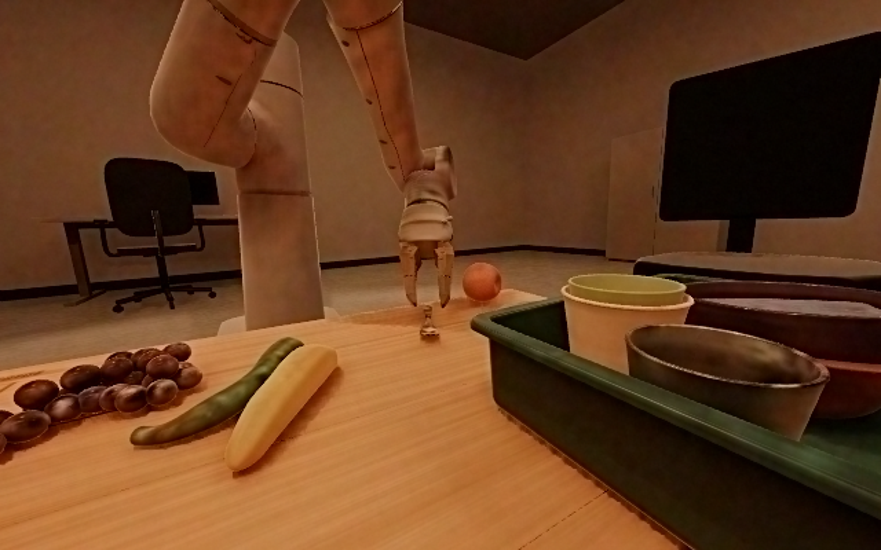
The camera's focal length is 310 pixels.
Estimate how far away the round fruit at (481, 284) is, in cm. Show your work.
Real size ≈ 7.2 cm
Endpoints: (481, 262), (481, 302)
Size in the image = 302 - 262 = 40 px
Depth = focal length * real size / size in the image = 310 * 7.2 / 40 = 55.8 cm
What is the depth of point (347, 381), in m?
0.313
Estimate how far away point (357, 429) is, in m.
0.239
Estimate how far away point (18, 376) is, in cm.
34.8
